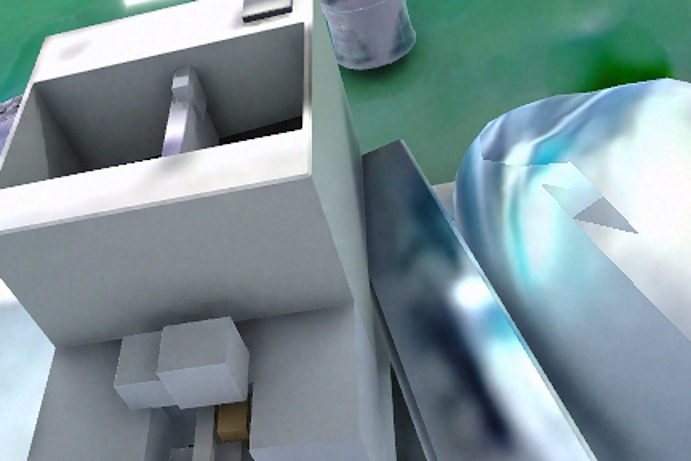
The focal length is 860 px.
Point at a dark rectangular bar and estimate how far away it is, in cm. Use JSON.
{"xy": [475, 412], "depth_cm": 30.5}
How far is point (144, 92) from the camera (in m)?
0.35
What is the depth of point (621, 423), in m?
0.30
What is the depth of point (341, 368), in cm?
29.6
